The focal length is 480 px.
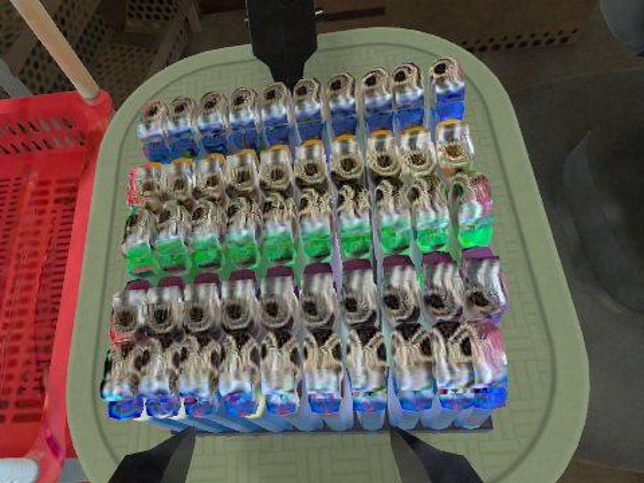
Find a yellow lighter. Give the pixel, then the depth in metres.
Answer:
(413, 160), 0.165 metres

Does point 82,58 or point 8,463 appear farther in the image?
point 82,58

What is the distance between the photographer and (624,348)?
57.3cm

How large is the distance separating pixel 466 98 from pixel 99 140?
43.6 centimetres

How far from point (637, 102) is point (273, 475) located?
0.703 m

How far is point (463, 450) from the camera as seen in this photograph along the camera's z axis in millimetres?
320

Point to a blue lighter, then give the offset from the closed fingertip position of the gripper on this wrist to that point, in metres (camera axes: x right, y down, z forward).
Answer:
(450, 70), offset (0.056, -0.126, 0.014)

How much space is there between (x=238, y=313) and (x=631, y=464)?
612mm

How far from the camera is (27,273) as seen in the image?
0.616 metres

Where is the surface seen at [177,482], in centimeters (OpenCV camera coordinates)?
(-4.0, 6.7, 13.1)

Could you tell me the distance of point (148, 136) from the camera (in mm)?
187

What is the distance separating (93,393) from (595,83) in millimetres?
764

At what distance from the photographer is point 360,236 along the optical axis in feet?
0.528

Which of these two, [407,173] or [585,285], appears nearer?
[407,173]

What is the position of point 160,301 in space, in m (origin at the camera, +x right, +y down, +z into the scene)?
(-0.053, 0.020, 0.155)

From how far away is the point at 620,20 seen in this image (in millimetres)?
440

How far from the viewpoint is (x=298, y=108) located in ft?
0.589

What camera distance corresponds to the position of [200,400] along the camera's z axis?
14.5cm

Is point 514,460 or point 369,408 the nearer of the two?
point 369,408
